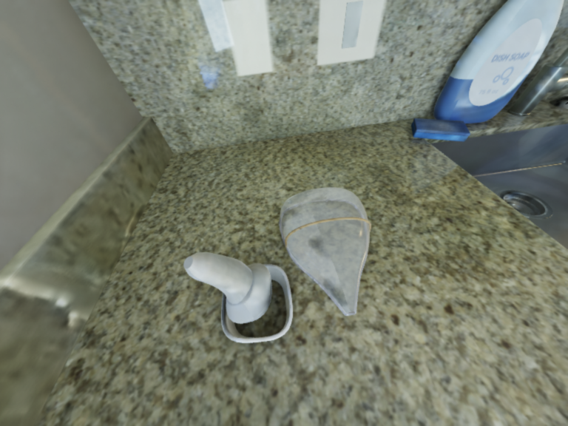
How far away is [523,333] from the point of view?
201mm

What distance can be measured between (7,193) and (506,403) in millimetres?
551

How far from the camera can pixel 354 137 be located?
19.56 inches

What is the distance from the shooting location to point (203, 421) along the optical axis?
0.178 metres

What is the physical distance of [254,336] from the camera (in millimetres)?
219

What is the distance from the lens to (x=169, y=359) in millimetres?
212

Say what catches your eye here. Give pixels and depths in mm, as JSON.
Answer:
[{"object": "blue sponge", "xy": [447, 132], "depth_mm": 441}, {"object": "dish soap bottle", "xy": [523, 43], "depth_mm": 370}]

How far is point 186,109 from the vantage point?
445 mm

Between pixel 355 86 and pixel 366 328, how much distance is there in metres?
0.519

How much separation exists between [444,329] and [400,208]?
0.185m

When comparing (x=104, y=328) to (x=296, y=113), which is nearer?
(x=104, y=328)

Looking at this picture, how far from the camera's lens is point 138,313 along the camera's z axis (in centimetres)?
24.7

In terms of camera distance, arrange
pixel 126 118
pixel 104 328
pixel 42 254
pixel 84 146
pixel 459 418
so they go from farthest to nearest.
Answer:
pixel 126 118 → pixel 84 146 → pixel 104 328 → pixel 42 254 → pixel 459 418

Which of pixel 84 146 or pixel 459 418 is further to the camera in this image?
pixel 84 146

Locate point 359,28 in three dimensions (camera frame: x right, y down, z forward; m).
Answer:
(0.155, -0.381, 0.378)

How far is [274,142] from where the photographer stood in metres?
0.516

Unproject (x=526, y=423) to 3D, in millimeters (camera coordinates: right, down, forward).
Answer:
(213, 185, 161)

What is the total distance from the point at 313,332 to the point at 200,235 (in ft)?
0.770
